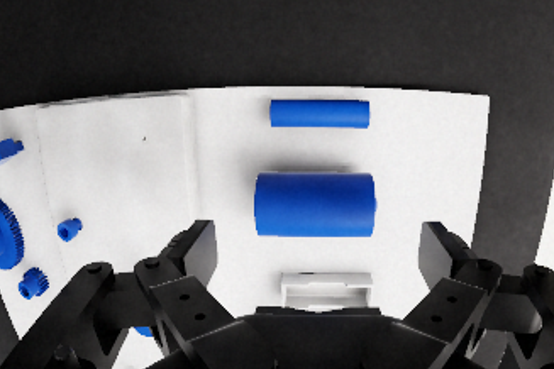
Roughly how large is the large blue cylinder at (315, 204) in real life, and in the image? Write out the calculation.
True span ~ 5.8 cm
Edges: (254, 204), (377, 204)
Apparent span = 377 - 254 = 123 px
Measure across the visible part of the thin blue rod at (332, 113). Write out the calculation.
True span ~ 5.0 cm
Edges: (269, 112), (370, 114)
Apparent span = sqrt((370 - 269)**2 + (114 - 112)**2) = 101 px
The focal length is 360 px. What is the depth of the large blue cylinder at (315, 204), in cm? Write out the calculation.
Distance = focal length * true span / apparent span = 360 * 5.8 / 123 = 17.0 cm
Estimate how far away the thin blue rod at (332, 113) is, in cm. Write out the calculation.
Distance = focal length * true span / apparent span = 360 * 5.0 / 101 = 17.8 cm
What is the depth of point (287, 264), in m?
0.215
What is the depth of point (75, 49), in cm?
18.4
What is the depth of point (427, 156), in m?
0.194
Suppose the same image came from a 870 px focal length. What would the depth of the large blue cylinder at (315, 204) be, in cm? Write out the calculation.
Distance = focal length * true span / apparent span = 870 * 5.8 / 123 = 41.0 cm
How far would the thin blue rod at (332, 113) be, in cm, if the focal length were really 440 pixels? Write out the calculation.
Distance = focal length * true span / apparent span = 440 * 5.0 / 101 = 21.8 cm
